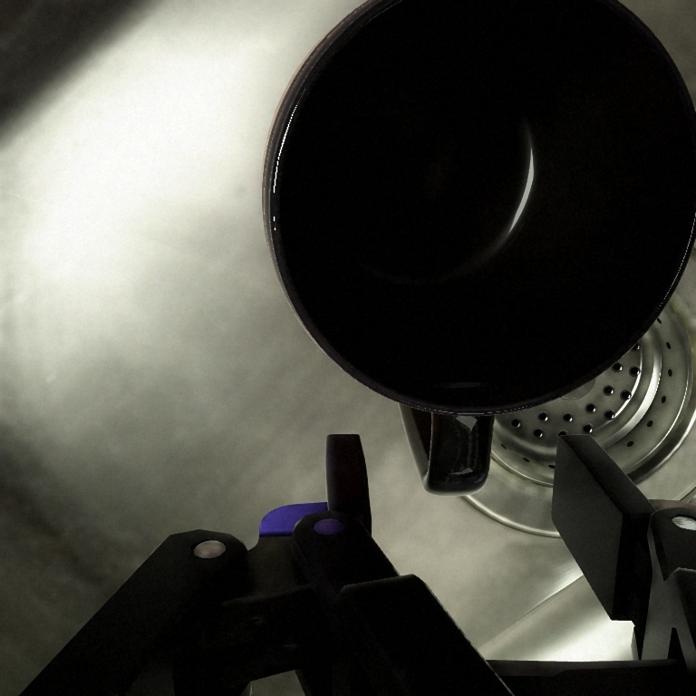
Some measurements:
extra depth of the spot at pixel (403, 436) over the spot at pixel (613, 668): 7.1 inches
the spot at pixel (64, 63) vs the spot at pixel (370, 444) closest: the spot at pixel (64, 63)
the spot at pixel (44, 344) camera distance: 10.2 inches
the spot at pixel (694, 681) camera depth: 3.5 inches
the spot at pixel (178, 19) to the spot at pixel (694, 681) dist: 8.7 inches
3D distance between the spot at pixel (64, 63) and the spot at pixel (370, 444): 6.3 inches
point-to-point distance the spot at pixel (613, 668)–the spot at pixel (403, 436): 7.1 inches
the spot at pixel (178, 19) depth from viewpoint: 9.2 inches
